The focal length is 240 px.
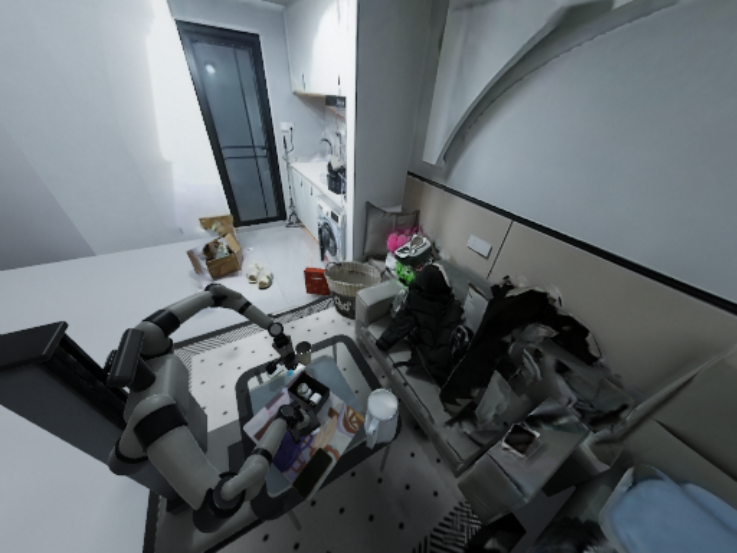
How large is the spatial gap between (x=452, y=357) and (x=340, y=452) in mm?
721

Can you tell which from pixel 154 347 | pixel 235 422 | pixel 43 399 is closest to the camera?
pixel 43 399

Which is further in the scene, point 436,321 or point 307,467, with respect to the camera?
point 436,321

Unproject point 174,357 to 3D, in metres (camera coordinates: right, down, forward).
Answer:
(-0.630, 0.265, 0.777)

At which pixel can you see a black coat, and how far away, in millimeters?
(497, 333), 1225 millimeters

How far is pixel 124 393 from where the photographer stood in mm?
719

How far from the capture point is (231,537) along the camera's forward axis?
3.450 feet

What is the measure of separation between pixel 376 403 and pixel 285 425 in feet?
1.25

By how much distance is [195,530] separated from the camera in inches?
39.39

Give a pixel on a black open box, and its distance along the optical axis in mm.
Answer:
(318,388), 1260 mm

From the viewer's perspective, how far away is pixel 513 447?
1.01 metres

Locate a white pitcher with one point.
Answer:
(376, 419)

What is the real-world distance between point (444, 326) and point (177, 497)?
1.50m

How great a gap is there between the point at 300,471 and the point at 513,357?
3.839 ft

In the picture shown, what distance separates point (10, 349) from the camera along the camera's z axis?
49.8cm

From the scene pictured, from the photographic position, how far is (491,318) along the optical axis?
1.24m

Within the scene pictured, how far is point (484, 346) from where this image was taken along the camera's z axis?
1.20 meters

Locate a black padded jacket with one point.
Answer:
[429,337]

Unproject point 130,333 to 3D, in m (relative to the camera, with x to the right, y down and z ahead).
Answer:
(-0.662, 0.158, 0.664)

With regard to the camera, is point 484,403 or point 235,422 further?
point 235,422

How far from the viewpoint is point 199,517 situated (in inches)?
20.02
